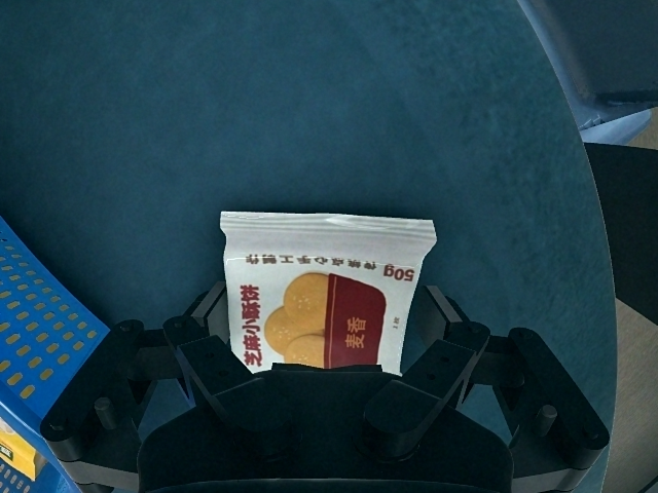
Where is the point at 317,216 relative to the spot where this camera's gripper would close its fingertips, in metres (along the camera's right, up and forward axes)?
(-0.004, 0.037, -0.014)

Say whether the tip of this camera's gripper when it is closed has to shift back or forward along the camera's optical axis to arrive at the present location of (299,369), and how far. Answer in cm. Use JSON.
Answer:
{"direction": "back", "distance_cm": 6.8}

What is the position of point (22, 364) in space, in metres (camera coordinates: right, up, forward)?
(-0.130, -0.050, 0.090)

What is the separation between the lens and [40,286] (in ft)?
0.444

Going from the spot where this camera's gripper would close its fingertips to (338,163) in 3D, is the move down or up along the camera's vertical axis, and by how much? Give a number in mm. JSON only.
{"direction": "up", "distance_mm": 62}

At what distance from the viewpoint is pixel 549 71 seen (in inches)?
5.14

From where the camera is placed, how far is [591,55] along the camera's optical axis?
0.714ft

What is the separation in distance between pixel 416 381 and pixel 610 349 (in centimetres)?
24.2

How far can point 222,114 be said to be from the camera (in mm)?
137

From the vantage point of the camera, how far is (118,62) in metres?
0.125

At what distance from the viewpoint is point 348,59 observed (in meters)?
0.131

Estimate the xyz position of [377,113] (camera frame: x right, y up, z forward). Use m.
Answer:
(0.022, 0.060, 0.139)

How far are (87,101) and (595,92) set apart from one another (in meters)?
0.439

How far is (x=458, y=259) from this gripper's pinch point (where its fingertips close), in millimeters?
70

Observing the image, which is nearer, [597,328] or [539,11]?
[597,328]

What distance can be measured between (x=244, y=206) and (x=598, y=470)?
52.0 cm

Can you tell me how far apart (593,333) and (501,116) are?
0.569 ft

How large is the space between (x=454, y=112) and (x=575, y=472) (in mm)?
147

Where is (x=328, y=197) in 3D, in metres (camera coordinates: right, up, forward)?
(0.000, 0.022, 0.150)

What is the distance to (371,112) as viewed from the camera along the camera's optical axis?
139mm

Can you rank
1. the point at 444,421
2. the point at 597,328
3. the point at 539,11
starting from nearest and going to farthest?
1. the point at 444,421
2. the point at 597,328
3. the point at 539,11

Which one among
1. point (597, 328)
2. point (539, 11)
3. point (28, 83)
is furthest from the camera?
point (539, 11)

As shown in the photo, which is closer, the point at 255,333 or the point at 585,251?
the point at 255,333

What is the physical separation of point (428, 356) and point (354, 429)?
0.029 m

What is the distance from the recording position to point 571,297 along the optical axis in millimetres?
171

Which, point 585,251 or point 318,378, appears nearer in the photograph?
point 318,378

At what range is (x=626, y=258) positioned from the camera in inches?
10.06
